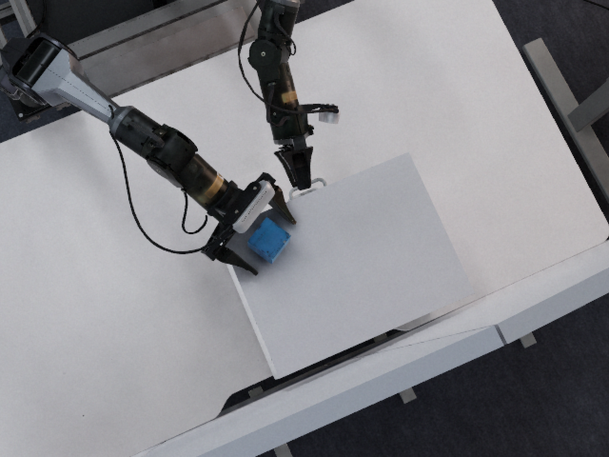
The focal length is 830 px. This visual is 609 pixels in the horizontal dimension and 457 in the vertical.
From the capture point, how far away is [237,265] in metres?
1.316

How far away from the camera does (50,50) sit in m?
1.274

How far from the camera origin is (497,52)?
71.85 inches

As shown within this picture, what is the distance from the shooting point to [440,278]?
54.04 inches

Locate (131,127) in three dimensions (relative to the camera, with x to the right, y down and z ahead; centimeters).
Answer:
(-25.8, -15.1, 123.5)

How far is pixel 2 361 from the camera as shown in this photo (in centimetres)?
164.0

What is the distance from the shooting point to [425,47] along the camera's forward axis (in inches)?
71.57

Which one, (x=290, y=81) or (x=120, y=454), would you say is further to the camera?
(x=120, y=454)

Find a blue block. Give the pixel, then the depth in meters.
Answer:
(265, 236), 1.317 meters

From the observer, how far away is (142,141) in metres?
1.234

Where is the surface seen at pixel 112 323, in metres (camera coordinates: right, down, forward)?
(-0.387, 0.191, 1.667)

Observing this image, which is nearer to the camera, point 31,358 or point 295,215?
point 295,215

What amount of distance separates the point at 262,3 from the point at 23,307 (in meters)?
1.363

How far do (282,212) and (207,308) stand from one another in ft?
1.357

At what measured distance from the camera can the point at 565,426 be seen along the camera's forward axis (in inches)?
95.61

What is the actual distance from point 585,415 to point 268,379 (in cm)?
92.8

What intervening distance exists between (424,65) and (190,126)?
52.4 cm

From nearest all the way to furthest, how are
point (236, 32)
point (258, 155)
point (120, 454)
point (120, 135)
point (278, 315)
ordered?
point (120, 135) → point (278, 315) → point (120, 454) → point (258, 155) → point (236, 32)
